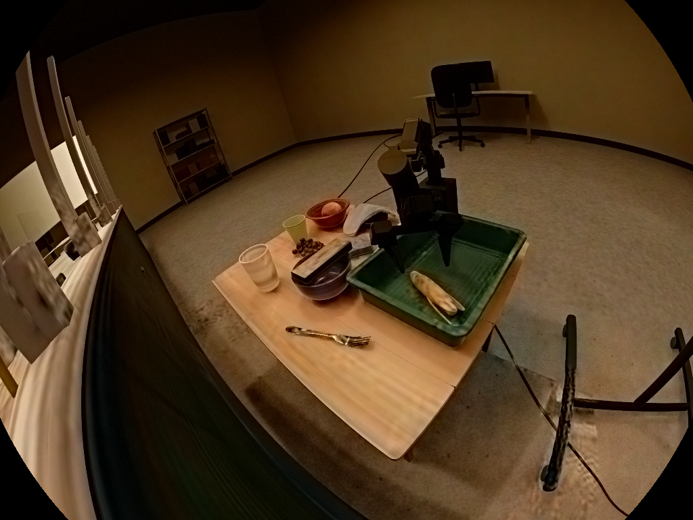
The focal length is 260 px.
> Identify the one closer to the camera: the red brown bowl at column 345, row 204 or the beige block at column 311, row 269.
beige block
> Depth reading at the light green cup at column 299, row 229, in cm? A rough figure will do.
83
> Which of the white cup at column 257, row 265 and the folded cloth at column 354, row 224 is the camera farther from?
folded cloth
> does the camera sit more than 100 cm from the surface at column 392, row 271
Answer yes or no.
no
> What is the distance between the camera and the surface at column 281, row 346, in cm? A rough figure will do.
52
